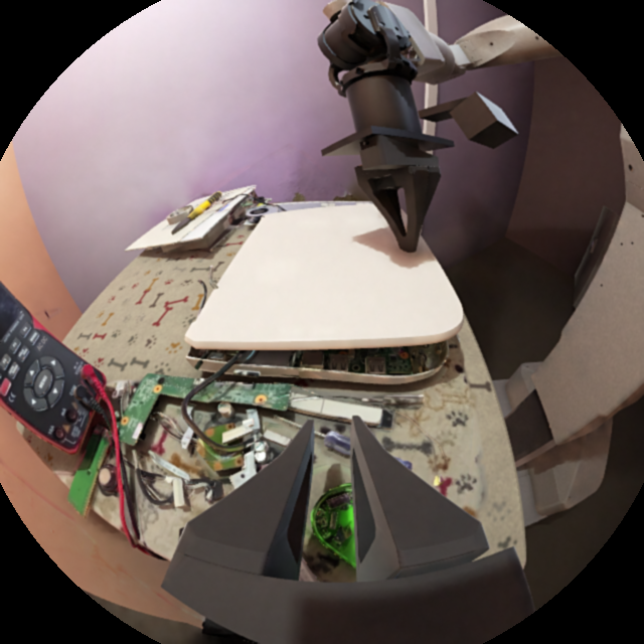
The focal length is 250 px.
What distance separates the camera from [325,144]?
2.053 feet

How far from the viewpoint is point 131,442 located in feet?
0.39

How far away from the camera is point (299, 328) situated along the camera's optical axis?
0.15 meters

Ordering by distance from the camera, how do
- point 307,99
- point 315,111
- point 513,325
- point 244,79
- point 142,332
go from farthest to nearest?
point 513,325
point 315,111
point 307,99
point 244,79
point 142,332

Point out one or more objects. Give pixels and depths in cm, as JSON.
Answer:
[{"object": "white flat panel", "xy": [156, 233], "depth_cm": 36.6}, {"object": "green circuit board", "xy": [101, 453], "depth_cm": 11.6}, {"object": "long white block", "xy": [332, 410], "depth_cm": 15.1}]

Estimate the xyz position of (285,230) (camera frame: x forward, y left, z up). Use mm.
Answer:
(276, 43, 107)

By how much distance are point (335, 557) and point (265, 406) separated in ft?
0.34

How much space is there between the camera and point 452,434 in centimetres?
13.9

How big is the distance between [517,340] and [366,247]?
4.668ft

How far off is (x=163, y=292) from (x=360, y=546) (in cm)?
31.6

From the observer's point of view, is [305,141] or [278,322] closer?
[278,322]

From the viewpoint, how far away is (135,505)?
0.323 ft

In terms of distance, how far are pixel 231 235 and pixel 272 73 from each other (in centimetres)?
50.3

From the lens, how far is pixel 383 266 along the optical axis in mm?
197

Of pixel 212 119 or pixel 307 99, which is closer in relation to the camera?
pixel 212 119

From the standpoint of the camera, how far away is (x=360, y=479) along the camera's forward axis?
83 mm

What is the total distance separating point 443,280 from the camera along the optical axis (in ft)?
0.58

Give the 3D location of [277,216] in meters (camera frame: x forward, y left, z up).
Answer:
(0.321, 0.062, 0.147)
